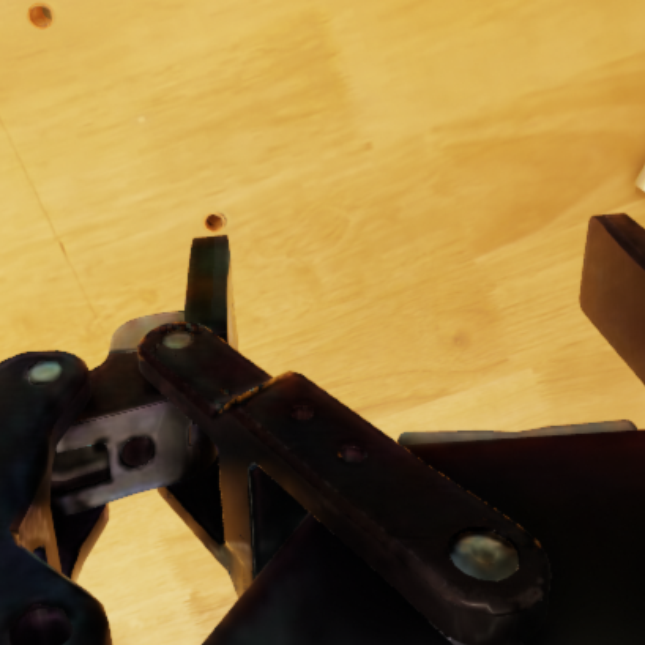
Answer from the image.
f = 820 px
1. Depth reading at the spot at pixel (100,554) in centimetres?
50.7
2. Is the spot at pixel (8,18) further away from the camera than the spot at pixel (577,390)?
nope
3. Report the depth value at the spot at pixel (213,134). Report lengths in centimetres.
40.3
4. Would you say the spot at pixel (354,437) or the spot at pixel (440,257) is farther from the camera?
spot at pixel (440,257)
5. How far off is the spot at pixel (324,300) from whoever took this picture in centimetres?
44.9
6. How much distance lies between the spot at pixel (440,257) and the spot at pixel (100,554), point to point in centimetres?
27.1
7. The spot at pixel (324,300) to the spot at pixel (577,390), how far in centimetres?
15.9
